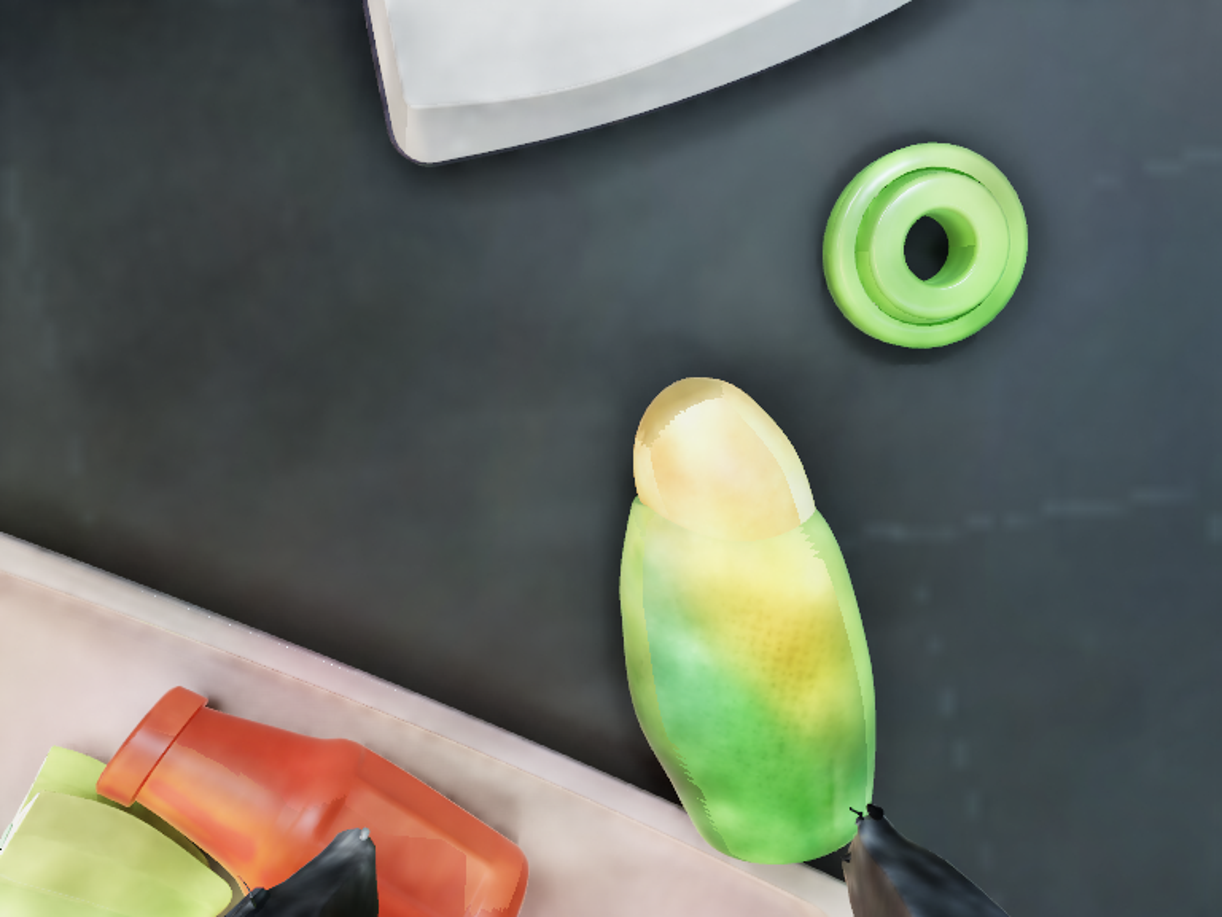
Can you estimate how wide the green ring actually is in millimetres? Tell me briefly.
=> Roughly 35 mm.
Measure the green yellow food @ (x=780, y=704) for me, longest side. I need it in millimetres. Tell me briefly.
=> I'd guess 83 mm.
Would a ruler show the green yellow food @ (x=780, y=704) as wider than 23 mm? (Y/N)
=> Y
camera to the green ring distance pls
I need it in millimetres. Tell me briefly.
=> I'd estimate 160 mm.
